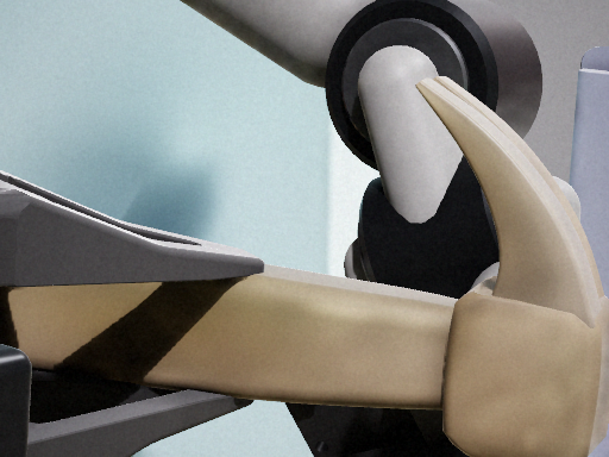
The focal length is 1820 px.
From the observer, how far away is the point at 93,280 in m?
0.40

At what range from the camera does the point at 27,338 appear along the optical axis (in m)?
0.45

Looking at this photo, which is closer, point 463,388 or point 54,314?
point 463,388

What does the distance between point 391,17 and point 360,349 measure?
8.79 inches

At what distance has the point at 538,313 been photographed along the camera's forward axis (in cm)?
40.4

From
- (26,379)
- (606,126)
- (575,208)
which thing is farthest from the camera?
(606,126)

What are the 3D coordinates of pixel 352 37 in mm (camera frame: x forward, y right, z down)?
(629, 17, -66)

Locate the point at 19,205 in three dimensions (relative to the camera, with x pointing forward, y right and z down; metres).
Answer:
(0.383, -0.060, -0.005)

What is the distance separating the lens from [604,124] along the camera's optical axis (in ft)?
4.10

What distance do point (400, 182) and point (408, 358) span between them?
0.19 meters

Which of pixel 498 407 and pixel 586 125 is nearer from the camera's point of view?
pixel 498 407

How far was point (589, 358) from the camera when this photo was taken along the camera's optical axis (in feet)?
1.31

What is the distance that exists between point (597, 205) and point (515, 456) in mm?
869

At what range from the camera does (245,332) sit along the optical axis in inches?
17.02

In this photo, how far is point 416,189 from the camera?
59.8 centimetres

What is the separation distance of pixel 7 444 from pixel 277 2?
34.6 cm

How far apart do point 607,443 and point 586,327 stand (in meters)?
0.91

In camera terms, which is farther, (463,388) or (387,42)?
(387,42)

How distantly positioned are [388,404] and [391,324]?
0.02 metres

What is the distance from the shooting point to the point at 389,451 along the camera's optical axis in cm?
52.1

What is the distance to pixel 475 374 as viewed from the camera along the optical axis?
410 mm

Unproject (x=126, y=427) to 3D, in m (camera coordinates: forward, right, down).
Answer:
(0.415, -0.041, 0.045)

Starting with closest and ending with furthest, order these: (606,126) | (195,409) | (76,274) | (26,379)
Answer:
(26,379), (76,274), (195,409), (606,126)
